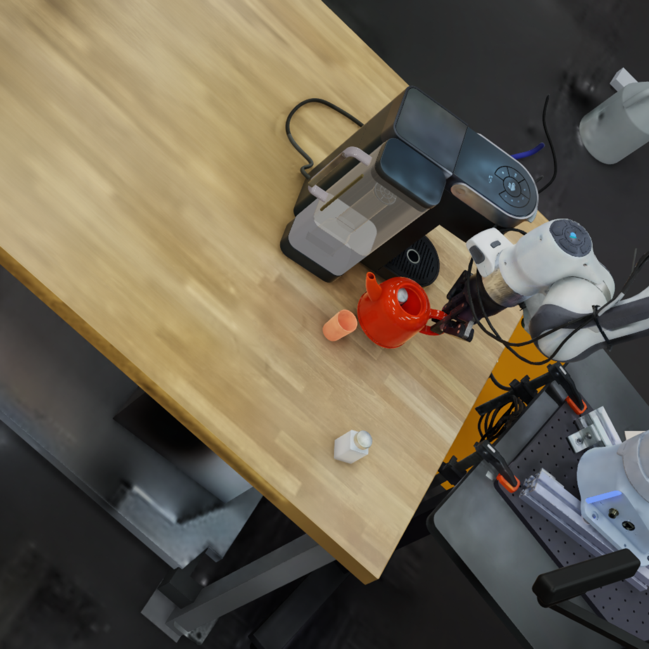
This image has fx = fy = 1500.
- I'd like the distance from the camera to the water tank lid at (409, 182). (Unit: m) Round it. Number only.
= 2.3
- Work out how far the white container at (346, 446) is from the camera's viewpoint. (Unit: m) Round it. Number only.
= 2.4
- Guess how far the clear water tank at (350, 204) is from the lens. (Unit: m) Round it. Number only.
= 2.4
